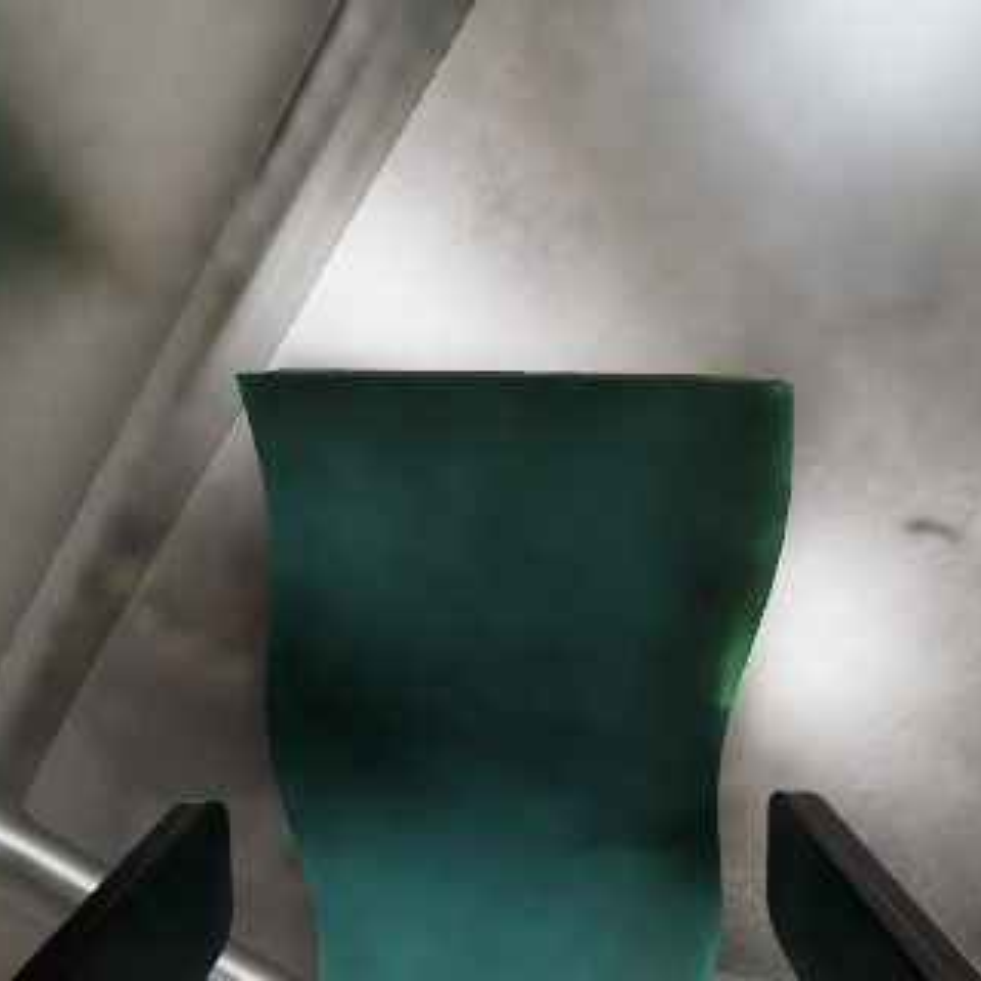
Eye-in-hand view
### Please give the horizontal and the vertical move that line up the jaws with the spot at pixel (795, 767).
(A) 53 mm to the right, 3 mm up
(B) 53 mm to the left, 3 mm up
(A)

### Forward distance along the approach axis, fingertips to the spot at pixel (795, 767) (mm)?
8 mm.

